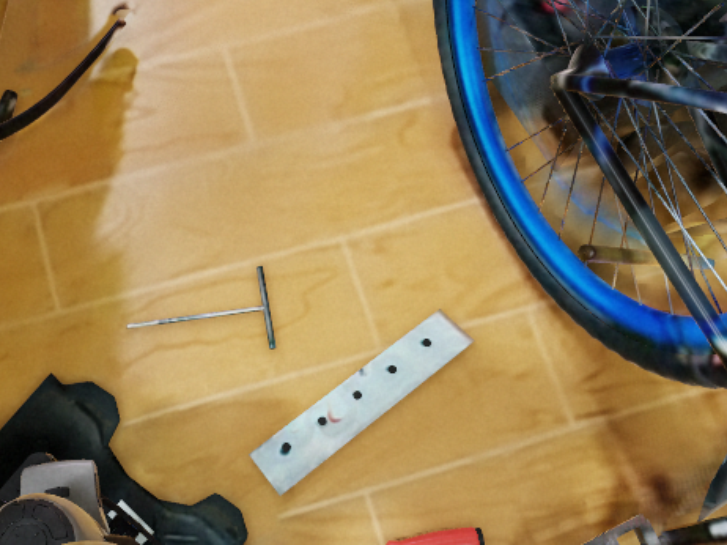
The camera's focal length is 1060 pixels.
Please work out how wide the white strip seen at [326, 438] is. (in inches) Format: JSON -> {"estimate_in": 2.2}
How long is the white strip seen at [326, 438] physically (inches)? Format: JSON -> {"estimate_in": 11.3}
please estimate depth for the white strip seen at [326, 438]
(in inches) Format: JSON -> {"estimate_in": 47.2}
